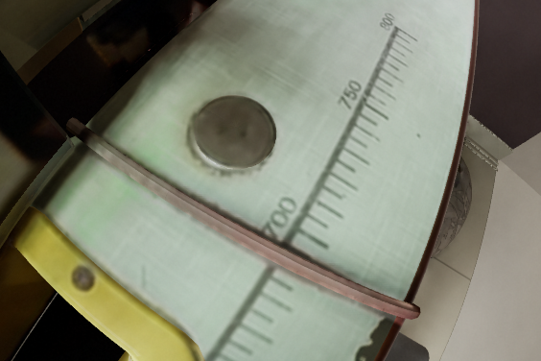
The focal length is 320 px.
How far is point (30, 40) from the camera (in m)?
0.072
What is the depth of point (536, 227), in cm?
92.1
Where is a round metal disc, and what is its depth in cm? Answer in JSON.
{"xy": [247, 132], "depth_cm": 9.2}
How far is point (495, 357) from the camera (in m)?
0.679
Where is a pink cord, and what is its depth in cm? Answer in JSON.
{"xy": [411, 312], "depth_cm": 6.9}
